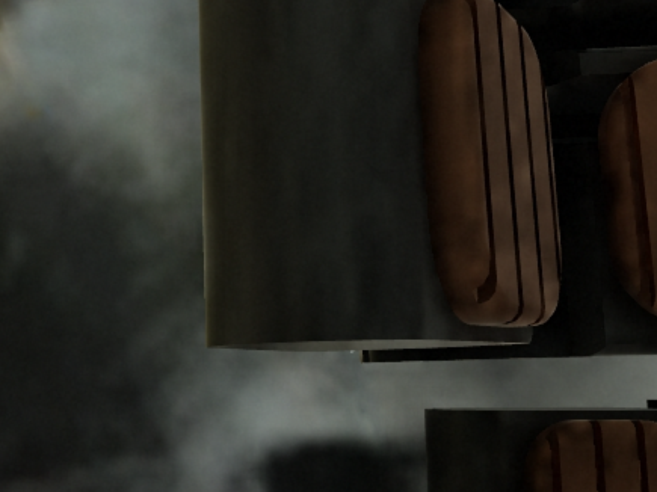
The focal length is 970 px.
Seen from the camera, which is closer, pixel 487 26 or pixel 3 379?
pixel 487 26

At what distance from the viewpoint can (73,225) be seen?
0.278 feet

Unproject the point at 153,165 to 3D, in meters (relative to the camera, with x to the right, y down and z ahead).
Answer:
(-0.017, -0.008, 0.093)

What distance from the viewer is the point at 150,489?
83 mm

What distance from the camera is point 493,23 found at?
51 mm

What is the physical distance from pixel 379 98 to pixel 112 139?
0.052 metres

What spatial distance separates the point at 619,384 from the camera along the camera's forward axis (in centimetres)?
13.9

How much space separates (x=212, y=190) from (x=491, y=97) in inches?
0.59

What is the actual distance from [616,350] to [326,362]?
0.135 ft

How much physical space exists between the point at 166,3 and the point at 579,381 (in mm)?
74

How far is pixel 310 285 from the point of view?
0.042 metres

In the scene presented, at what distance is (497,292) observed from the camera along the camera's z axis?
0.155 feet

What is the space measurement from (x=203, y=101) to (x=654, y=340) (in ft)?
0.114

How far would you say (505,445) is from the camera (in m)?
0.088

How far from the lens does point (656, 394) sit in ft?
0.476

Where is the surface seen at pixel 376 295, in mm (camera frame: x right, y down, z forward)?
(2, 2, 43)

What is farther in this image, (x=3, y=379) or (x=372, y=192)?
(x=3, y=379)

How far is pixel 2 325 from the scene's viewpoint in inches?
3.04

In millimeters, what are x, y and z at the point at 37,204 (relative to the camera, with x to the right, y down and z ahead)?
(-26, -4, 83)
